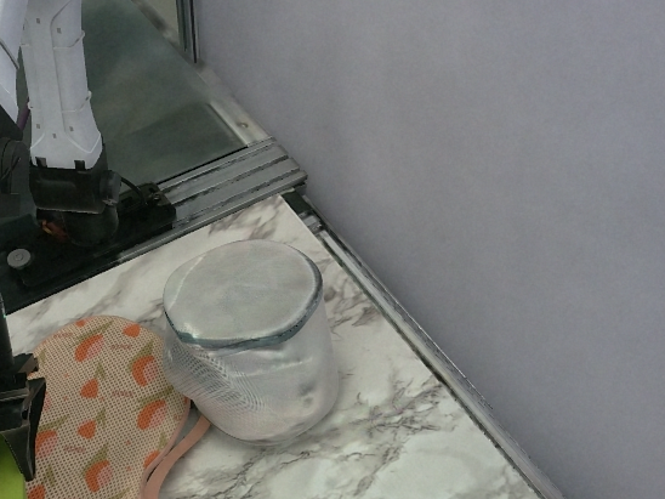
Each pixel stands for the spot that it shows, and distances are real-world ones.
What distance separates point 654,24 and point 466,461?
475 mm

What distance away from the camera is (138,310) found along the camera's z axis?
819mm

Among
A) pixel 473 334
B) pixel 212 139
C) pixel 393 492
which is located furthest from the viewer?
pixel 212 139

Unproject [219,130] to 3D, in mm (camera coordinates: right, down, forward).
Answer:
(-166, -174, 1013)

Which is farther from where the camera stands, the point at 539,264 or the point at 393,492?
the point at 393,492

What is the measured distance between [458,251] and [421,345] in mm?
147

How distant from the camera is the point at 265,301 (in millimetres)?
679

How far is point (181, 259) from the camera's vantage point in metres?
0.870

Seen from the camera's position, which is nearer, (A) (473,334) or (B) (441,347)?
(A) (473,334)

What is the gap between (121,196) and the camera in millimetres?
898

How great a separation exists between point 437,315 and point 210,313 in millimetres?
311

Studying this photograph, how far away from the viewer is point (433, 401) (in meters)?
0.785

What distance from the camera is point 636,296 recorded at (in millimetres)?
577

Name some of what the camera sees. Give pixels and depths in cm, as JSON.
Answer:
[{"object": "white round mesh laundry bag", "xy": [237, 341], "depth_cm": 64.0}]

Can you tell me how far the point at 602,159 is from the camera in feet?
1.790

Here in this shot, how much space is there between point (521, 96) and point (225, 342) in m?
0.338

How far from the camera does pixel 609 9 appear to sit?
48.5 centimetres

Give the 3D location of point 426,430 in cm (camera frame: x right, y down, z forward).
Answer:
(10.3, 19.7, 76.3)
